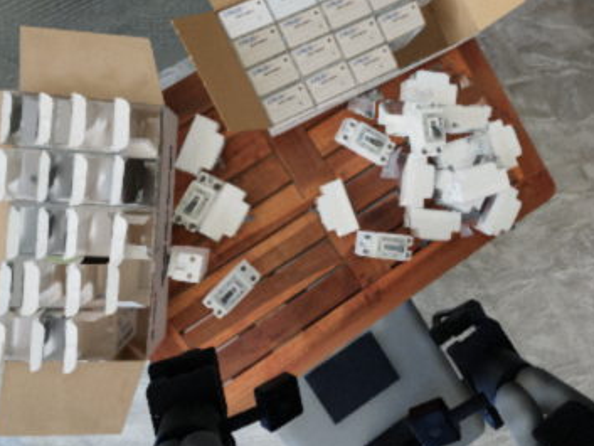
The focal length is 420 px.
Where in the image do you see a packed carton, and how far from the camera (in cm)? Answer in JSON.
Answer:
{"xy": [276, 108], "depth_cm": 54.6}

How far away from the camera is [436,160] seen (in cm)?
65.0

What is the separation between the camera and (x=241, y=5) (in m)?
0.53

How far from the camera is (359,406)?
1.08 meters

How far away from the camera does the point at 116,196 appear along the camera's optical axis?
1.664 feet

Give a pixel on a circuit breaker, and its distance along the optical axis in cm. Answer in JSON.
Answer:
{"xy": [177, 260], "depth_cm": 56.6}

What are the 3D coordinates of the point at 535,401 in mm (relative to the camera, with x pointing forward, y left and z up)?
(385, -223, -165)

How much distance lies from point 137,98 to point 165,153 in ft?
0.24

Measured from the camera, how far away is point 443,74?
24.26 inches

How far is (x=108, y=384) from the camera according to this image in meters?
0.55

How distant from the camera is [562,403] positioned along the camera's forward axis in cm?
37.1

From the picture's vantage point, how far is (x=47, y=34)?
0.50m

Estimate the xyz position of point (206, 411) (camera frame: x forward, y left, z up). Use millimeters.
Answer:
(418, 83, -175)

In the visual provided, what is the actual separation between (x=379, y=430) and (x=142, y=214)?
34.40 inches

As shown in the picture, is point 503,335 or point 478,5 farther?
point 478,5

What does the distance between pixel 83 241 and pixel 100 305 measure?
0.269 ft

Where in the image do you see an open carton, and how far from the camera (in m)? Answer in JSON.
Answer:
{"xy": [73, 292], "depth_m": 0.513}

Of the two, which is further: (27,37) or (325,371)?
(325,371)

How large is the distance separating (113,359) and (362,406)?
725 millimetres

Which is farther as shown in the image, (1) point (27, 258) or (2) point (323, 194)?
(2) point (323, 194)
